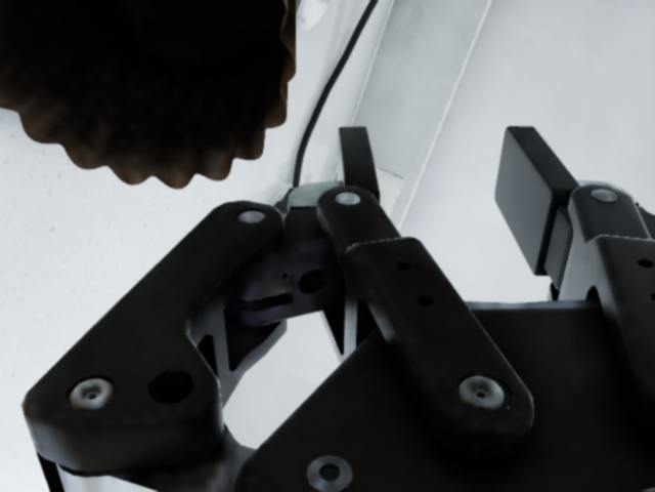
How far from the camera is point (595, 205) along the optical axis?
12.5 cm

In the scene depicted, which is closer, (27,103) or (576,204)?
(576,204)

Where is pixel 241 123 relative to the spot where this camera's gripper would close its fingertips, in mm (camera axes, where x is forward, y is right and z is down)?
(77, -59, -24)

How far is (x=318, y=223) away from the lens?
0.129 metres

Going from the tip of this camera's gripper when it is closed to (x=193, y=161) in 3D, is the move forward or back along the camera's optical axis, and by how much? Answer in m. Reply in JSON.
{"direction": "forward", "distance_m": 0.080}

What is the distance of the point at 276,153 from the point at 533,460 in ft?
1.737

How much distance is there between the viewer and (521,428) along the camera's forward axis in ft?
0.243

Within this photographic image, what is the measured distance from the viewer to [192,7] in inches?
10.30

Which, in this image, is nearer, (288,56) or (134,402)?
(134,402)

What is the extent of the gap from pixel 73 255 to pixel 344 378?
294mm

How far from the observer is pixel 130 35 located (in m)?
0.277

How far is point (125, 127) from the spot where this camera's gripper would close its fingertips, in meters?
0.140

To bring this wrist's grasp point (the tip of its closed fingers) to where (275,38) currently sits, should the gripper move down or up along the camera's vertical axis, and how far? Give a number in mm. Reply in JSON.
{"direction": "up", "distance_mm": 60}

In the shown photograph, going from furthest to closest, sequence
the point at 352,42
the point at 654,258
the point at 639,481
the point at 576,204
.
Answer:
the point at 352,42 > the point at 576,204 > the point at 654,258 > the point at 639,481

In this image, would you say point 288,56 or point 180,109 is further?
point 180,109

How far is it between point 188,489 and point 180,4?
22.4cm

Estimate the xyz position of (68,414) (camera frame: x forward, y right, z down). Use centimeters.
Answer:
(7.9, -3.1, 2.0)

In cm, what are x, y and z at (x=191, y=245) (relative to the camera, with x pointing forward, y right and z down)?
(11.1, -2.3, 0.0)

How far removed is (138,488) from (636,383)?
6.2 centimetres

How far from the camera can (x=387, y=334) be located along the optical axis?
92 millimetres

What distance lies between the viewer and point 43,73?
249 mm

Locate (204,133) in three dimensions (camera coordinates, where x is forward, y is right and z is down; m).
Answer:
(0.259, -0.048, -0.044)

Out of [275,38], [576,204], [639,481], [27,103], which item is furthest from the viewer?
[275,38]

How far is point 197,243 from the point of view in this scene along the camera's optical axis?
0.112 meters

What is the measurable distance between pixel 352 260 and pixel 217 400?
0.033 metres

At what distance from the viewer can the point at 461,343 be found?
0.278ft
